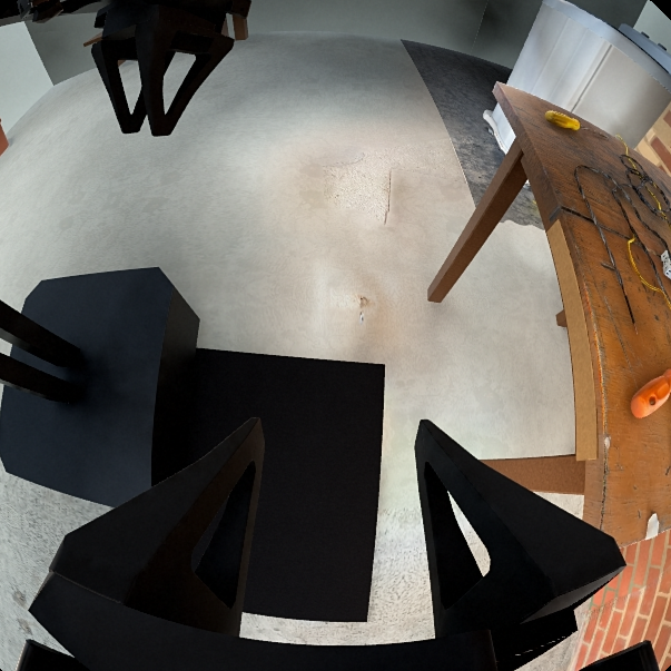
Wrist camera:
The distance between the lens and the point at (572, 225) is 0.27 m.
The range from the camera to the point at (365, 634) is 0.65 m.
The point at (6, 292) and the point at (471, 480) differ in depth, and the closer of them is the point at (471, 480).
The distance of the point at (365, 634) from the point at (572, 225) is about 1.08 m.
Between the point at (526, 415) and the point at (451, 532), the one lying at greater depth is the point at (526, 415).
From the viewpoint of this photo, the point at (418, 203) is 1.18 m away.
